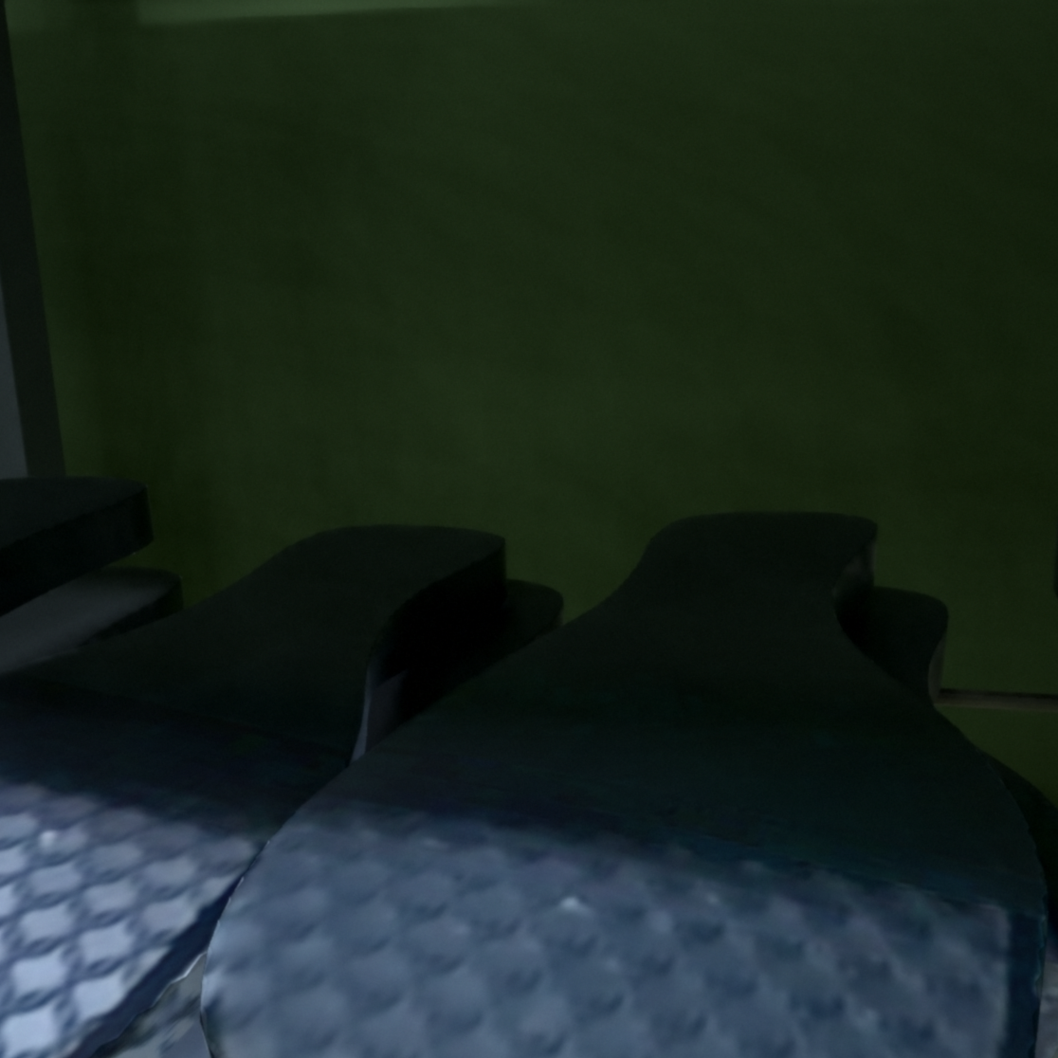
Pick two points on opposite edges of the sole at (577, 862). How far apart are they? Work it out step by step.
True size ≈ 9.2 cm
Edges: (252, 862), (1041, 862)
Apparent size = 1041 − 252 = 789 px
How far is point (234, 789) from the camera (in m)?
0.16
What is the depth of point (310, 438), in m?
0.90
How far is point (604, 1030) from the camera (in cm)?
9.9
